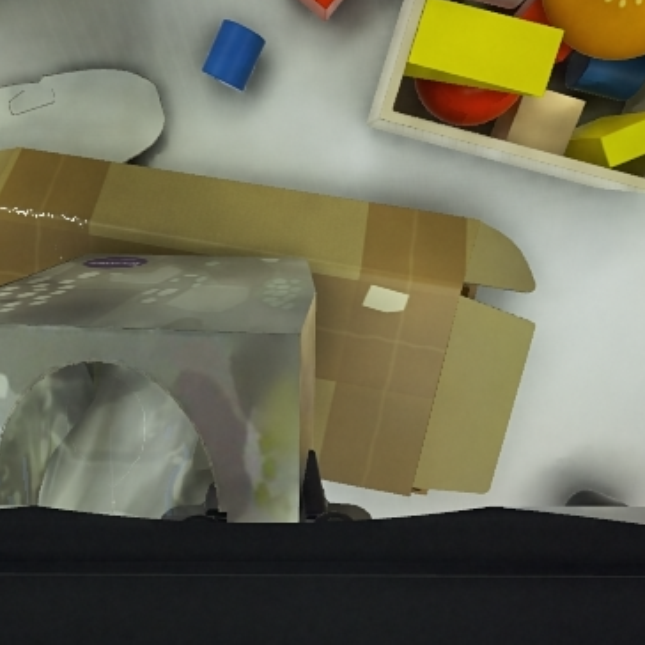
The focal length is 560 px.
- How far into the scene is the small yellow block at x=631, y=142, counting from the camera? I need it in centimeters. No need to be exact.
- 25 centimeters.
- The long yellow block at x=450, y=34, length end to end? I need it in centimeters. No need to be exact.
- 6 centimeters.
- Work out how far the long yellow block at x=450, y=34 is from the camera's viewpoint. I need it in centimeters. No need to be exact.
- 24 centimeters.
